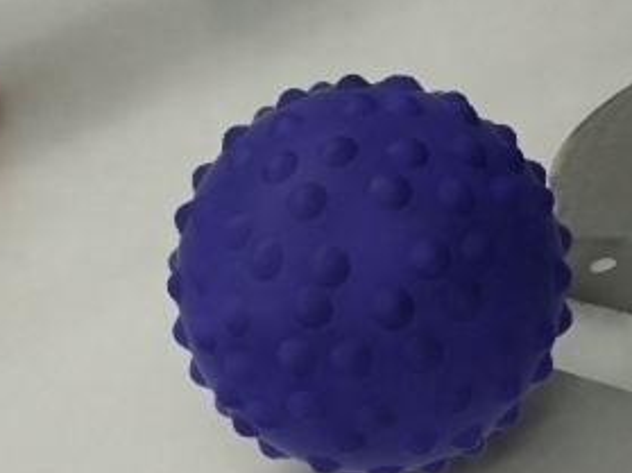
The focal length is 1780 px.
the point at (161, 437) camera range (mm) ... 438
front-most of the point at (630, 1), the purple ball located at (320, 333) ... purple ball located at (320, 333)
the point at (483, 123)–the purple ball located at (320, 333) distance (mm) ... 61
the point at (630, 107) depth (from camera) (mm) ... 481
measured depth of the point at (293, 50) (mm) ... 674
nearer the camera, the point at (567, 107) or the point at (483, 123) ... point at (483, 123)
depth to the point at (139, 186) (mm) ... 596
